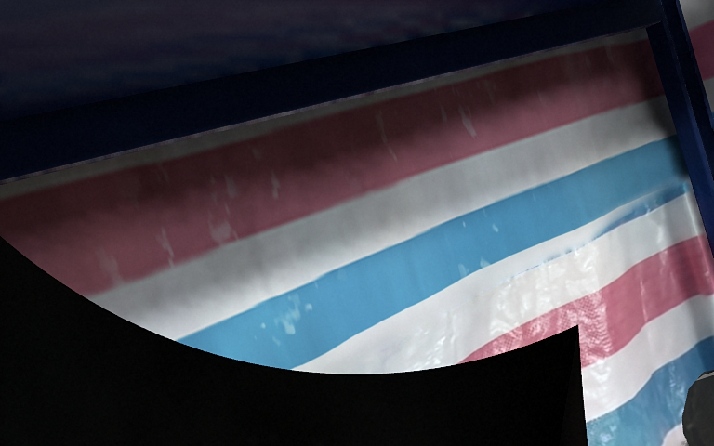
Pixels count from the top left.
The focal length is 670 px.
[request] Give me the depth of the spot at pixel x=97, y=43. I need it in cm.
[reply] 35.7 centimetres
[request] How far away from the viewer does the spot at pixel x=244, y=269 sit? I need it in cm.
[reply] 56.6 centimetres
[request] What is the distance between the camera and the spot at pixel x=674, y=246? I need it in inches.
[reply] 34.7 inches
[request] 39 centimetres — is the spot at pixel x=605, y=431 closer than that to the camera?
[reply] nope
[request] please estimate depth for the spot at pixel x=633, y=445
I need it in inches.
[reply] 30.1 inches
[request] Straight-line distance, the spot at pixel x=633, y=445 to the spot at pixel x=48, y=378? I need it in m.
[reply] 0.852 metres
